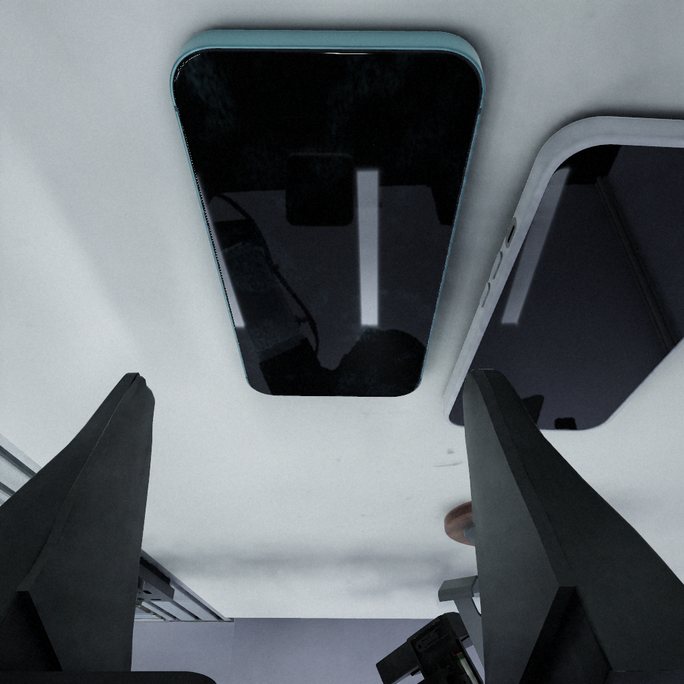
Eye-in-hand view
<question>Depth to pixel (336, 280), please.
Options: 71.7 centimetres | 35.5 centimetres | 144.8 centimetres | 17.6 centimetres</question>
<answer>17.6 centimetres</answer>
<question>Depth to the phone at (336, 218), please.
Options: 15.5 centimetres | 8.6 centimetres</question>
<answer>15.5 centimetres</answer>
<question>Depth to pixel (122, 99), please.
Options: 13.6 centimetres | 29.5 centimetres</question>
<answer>13.6 centimetres</answer>
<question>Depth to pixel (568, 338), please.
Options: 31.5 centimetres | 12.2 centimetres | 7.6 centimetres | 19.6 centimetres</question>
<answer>19.6 centimetres</answer>
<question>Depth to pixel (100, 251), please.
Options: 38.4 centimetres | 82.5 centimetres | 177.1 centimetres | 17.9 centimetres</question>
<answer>17.9 centimetres</answer>
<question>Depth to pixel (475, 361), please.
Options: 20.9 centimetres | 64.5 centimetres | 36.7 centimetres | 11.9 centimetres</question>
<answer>20.9 centimetres</answer>
